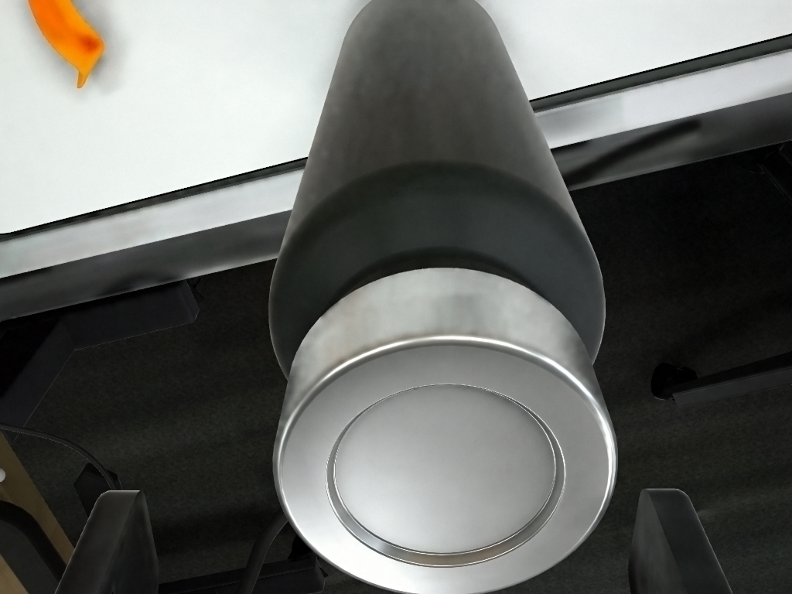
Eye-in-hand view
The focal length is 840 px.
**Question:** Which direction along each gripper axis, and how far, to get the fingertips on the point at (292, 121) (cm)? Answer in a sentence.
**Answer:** The hand-frame displacement from the fingertips to the point at (292, 121) is 4.7 cm left, 1.8 cm down and 26.5 cm forward.

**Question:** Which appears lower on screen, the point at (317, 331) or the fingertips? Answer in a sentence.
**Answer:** The fingertips are lower in the shot.

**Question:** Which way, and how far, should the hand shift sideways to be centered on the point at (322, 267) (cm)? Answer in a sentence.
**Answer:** Relative to the jaws, the side-to-side position of the point at (322, 267) is 1.4 cm left.

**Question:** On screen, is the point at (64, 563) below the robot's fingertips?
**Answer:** Yes.

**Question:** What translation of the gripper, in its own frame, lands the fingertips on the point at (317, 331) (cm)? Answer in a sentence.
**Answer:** Measured from the fingertips in the end effector's frame, the point at (317, 331) lies 1.3 cm left, 2.4 cm up and 1.3 cm forward.

